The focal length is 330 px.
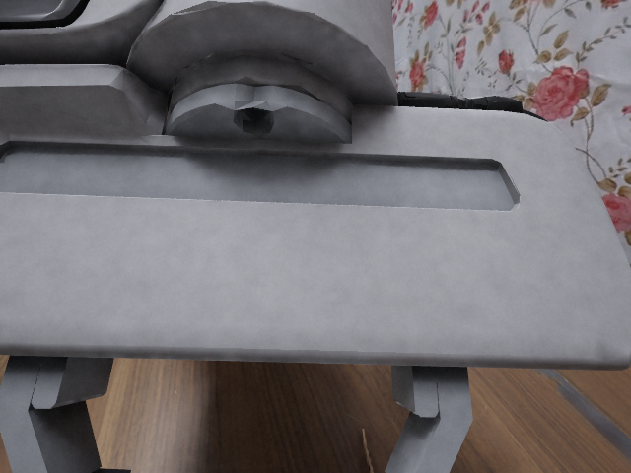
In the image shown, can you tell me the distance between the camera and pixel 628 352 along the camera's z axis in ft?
0.253

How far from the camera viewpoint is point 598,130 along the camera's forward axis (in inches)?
18.67

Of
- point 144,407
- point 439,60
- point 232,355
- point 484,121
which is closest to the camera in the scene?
point 232,355

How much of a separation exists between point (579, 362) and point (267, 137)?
0.095 metres

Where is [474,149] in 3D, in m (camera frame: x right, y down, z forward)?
(0.045, -0.025, 0.093)

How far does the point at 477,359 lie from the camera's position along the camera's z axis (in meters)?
0.076

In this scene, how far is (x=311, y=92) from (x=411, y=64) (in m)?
0.899

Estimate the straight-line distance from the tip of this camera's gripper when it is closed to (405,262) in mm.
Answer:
71

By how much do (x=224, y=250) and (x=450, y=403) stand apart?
0.066m

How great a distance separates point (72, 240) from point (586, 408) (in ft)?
1.166

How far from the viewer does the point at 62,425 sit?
8.3 cm

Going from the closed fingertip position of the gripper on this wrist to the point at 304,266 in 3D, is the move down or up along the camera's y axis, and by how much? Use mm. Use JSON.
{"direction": "up", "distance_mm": 64}

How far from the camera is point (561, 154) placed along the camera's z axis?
0.308ft

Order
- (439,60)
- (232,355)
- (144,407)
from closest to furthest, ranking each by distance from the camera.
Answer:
(232,355)
(144,407)
(439,60)

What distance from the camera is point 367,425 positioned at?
0.795 feet

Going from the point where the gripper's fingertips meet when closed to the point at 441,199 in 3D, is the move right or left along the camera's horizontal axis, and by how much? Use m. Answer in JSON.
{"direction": "right", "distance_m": 0.037}

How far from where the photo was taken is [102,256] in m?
0.080

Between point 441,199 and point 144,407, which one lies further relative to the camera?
point 144,407

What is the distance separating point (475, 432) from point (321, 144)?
253mm

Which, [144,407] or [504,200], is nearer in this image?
[504,200]

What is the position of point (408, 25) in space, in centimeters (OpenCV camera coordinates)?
(23.7, -53.7, 83.8)

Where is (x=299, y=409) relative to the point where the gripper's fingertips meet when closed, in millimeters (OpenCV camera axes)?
(-10, 60, 182)

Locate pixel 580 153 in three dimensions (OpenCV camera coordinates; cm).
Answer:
(40.1, -12.6, 50.0)

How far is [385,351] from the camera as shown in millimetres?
76

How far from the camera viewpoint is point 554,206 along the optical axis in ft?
0.290

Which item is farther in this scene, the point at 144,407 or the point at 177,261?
the point at 144,407

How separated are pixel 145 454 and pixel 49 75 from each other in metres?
0.233
